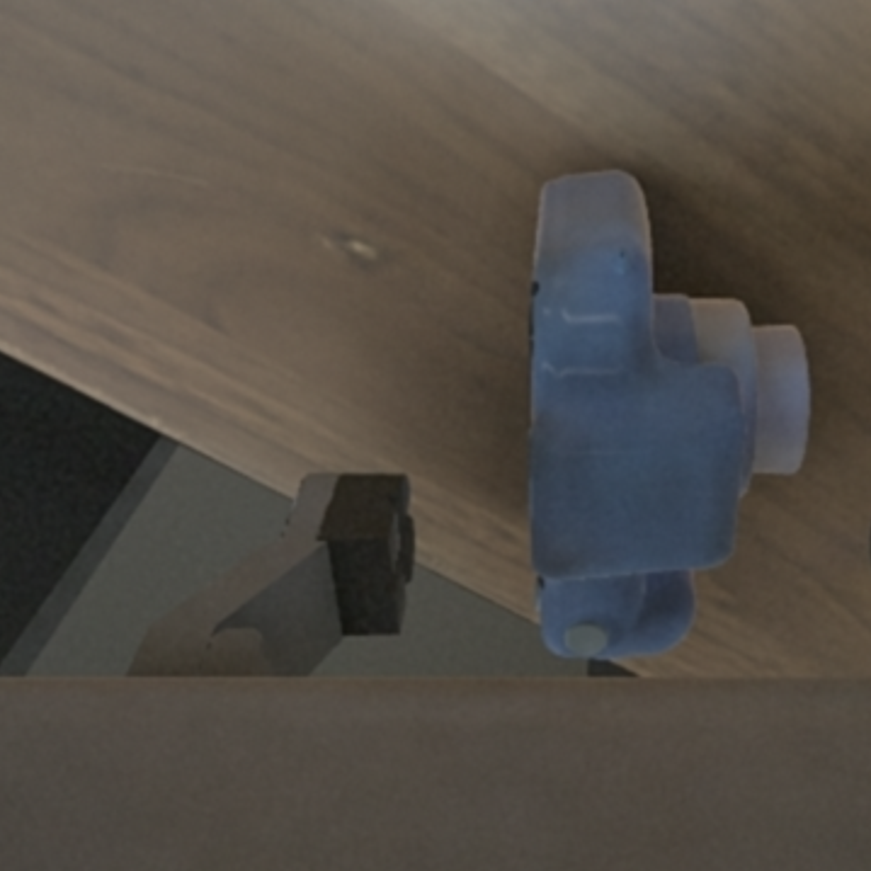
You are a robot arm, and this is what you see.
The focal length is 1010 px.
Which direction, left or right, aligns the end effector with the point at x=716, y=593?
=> Right.
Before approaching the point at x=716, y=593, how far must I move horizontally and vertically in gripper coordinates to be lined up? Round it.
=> Right 0.02 m; down 0.07 m.
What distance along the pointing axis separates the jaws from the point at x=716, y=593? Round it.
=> About 0.06 m.
